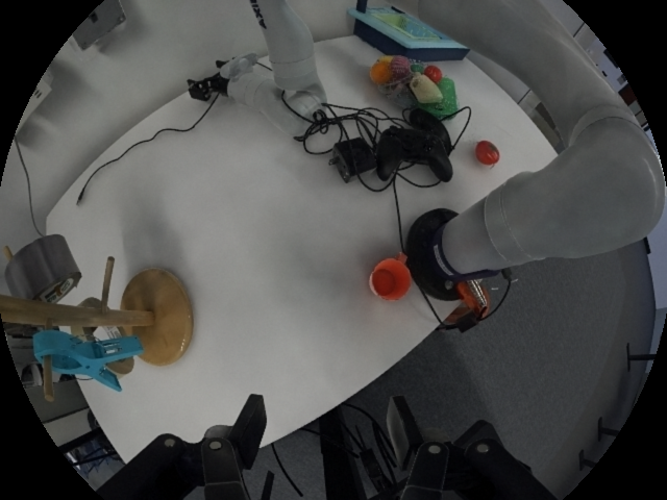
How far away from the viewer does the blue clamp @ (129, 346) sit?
~156 mm

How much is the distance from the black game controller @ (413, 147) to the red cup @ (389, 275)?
~223 mm

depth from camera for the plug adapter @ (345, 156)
~342 mm

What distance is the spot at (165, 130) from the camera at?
~389 mm

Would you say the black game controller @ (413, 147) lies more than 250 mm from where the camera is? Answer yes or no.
yes

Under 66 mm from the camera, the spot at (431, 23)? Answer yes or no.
no

